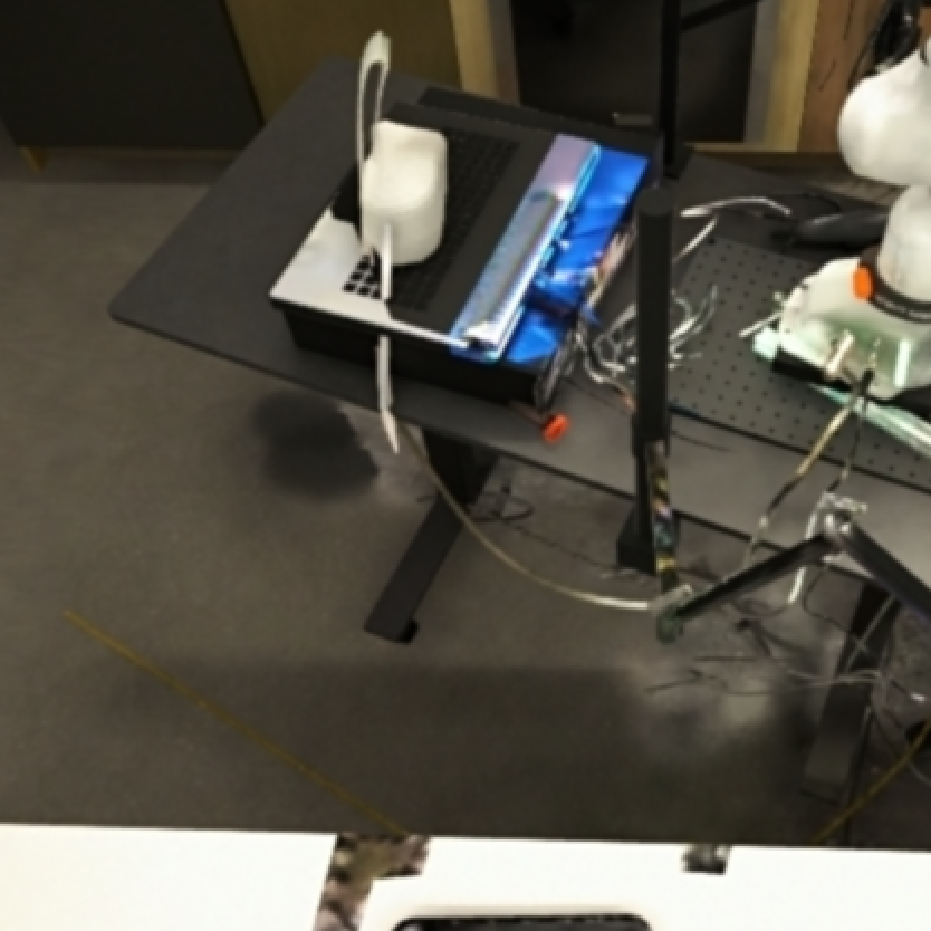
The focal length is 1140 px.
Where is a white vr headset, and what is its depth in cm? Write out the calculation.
Position in the image: (414, 219)
Edges: (359, 166), (446, 166)
Apparent size = 446 − 359 = 87 px
Physical size ≈ 10.7 cm
Depth = focal length × physical size ÷ apparent size = 1140 × 10.7 ÷ 87 = 140.2 cm
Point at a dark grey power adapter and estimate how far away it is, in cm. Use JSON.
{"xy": [871, 233], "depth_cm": 158.4}
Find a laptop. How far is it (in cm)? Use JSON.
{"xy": [494, 253], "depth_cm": 143.4}
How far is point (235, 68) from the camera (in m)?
2.469
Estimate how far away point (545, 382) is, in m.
1.391
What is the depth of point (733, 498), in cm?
137.7
